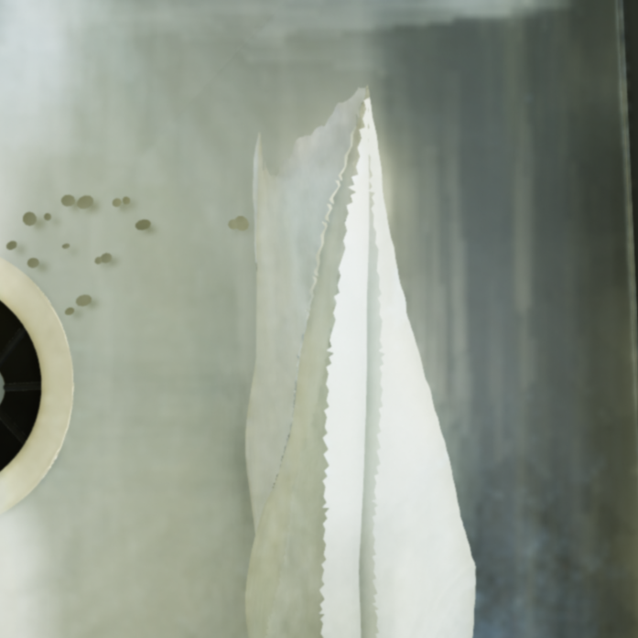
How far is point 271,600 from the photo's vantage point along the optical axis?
154 mm

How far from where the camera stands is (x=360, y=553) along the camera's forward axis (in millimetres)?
120

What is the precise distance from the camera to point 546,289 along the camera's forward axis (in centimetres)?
24.8

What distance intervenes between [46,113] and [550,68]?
19.8 cm

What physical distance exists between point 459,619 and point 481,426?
0.103 m

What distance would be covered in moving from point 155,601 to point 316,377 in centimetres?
16.0

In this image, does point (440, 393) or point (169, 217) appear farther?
point (169, 217)

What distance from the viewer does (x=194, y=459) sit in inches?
10.06

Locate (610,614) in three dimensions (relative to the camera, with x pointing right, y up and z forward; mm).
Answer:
(111, -113, 227)

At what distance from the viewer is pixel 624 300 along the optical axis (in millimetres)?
243

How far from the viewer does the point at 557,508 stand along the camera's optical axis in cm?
23.5

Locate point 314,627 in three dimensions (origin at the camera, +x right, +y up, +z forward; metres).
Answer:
(-0.001, -0.066, 0.134)

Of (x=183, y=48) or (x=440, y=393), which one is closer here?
(x=440, y=393)

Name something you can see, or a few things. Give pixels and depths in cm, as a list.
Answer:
- white paper [384,489]: 12.3 cm

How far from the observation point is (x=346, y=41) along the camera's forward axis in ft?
0.889

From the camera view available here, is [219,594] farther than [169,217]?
No

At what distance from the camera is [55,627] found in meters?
0.252

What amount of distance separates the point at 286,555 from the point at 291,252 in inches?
2.68
